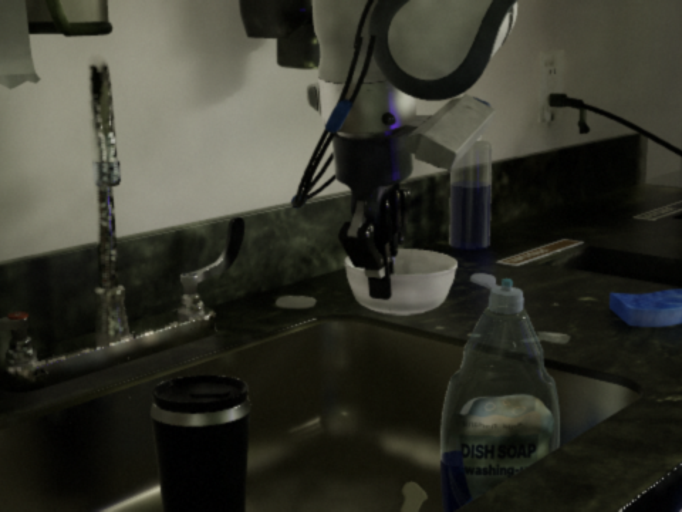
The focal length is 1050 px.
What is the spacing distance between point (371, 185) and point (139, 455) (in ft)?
1.123

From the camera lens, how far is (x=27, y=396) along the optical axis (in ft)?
3.082

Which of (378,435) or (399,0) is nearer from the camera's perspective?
(399,0)

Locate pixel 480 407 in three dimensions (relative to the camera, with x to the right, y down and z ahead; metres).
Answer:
(0.123, 0.133, 0.921)

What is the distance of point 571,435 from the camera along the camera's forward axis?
3.348ft

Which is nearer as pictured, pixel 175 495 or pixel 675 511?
pixel 675 511

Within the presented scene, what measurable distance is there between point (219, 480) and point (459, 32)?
420mm

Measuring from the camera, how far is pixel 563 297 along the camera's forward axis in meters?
1.240

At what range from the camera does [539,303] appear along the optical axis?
47.93 inches

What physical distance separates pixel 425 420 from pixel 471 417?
21.8 cm

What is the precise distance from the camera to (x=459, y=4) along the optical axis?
793 mm

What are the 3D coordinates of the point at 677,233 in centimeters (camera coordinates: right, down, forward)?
(50.6, -3.3, 158.2)

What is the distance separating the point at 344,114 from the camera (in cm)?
82.0

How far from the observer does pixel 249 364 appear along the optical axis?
3.631 feet

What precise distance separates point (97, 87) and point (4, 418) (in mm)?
292

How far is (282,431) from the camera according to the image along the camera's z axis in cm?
115.1

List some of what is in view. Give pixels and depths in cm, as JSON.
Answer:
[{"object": "faucet spout", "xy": [100, 152], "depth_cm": 86.4}, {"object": "white bowl", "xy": [419, 288], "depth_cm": 104.4}, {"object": "clear bottle", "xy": [465, 189], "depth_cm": 146.4}, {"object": "faucet handle", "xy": [229, 258], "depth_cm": 116.1}, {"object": "black cup", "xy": [199, 441], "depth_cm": 87.6}]

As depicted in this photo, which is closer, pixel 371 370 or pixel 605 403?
pixel 605 403
